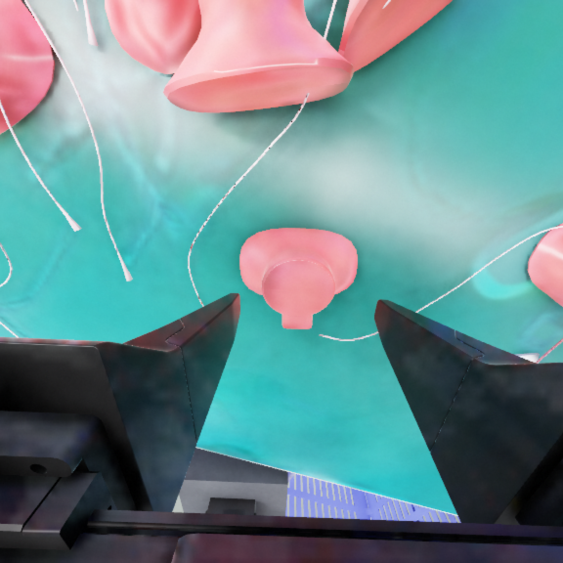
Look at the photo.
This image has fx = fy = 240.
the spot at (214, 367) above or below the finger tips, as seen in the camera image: below
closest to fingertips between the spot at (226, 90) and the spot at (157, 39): the spot at (226, 90)
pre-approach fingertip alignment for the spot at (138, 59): left by 8.8cm; up by 11.2cm
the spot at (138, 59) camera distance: 12.4cm
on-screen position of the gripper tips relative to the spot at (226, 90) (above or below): below
